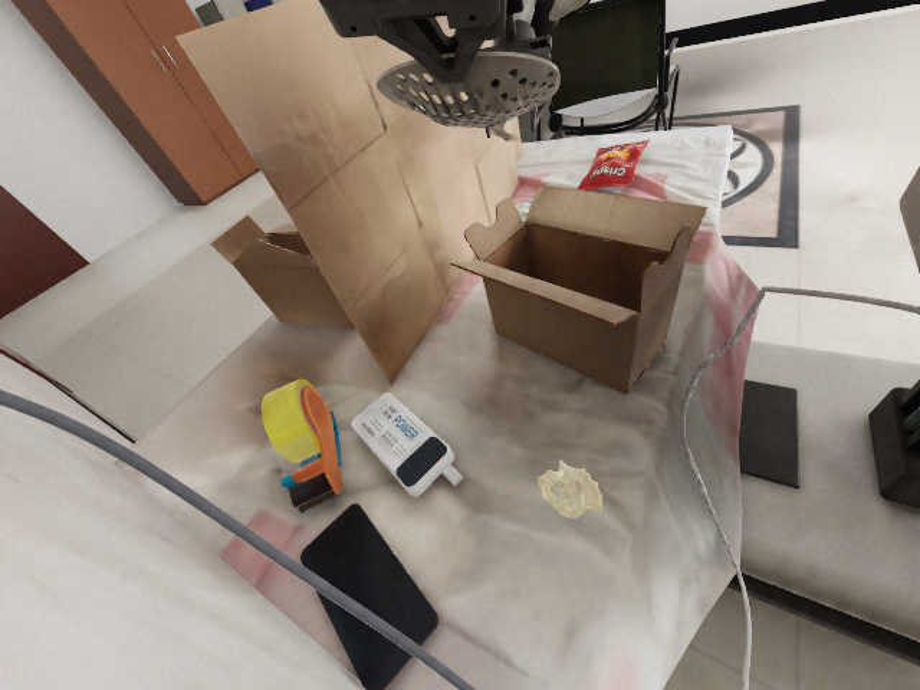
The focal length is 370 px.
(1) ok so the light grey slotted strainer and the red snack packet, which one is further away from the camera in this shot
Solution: It's the red snack packet.
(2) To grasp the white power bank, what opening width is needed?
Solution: I'd say 68 millimeters.
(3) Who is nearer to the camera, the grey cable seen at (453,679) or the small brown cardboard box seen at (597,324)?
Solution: The grey cable, it seems.
